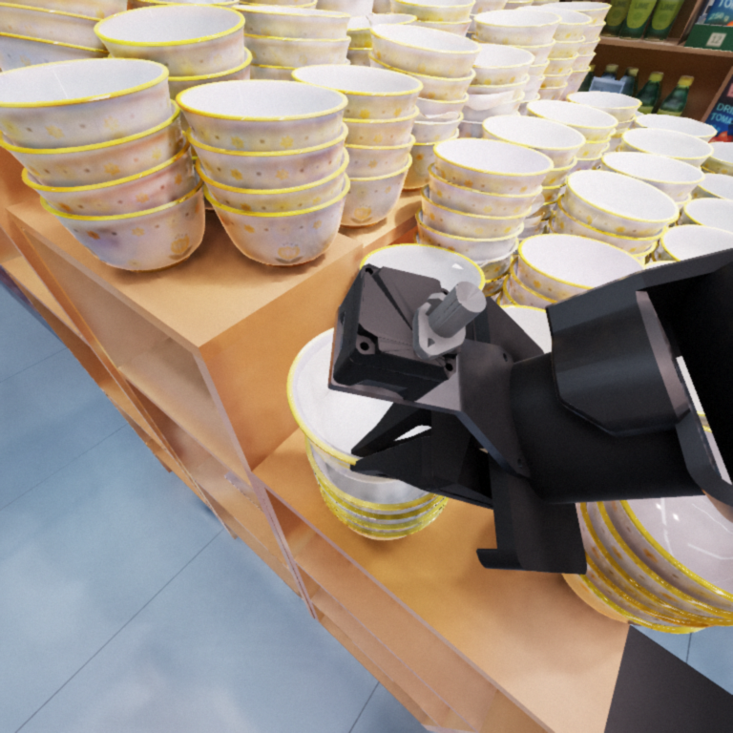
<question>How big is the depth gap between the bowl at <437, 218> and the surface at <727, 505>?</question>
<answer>About 30.2 cm.</answer>
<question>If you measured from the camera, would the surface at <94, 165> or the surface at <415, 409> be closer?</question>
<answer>The surface at <415, 409>.</answer>
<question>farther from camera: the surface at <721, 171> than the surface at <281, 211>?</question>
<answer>Yes.</answer>
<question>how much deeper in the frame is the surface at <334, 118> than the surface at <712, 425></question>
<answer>About 14.9 cm.</answer>
